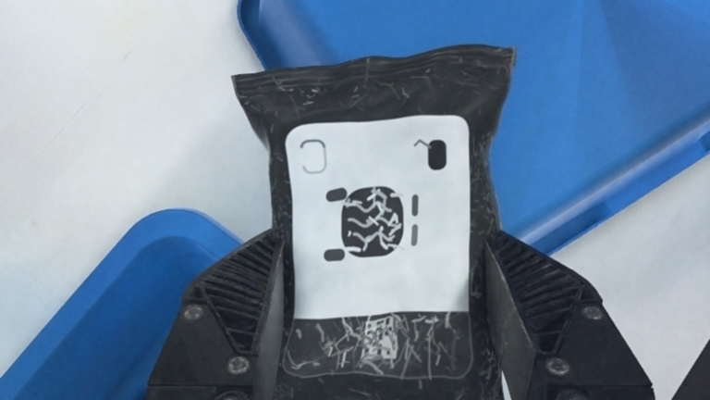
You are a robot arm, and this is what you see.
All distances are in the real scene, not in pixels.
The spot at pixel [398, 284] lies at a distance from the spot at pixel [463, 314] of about 2.2 cm.
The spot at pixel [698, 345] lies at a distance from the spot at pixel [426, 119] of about 25.9 cm.
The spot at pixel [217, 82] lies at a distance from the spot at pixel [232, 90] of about 1.1 cm.
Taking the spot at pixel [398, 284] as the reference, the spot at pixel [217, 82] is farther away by 16.9 cm.
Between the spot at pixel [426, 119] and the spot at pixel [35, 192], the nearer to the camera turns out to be the spot at pixel [426, 119].
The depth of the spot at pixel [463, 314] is 17.1 cm.
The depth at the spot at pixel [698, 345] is 31.9 cm.
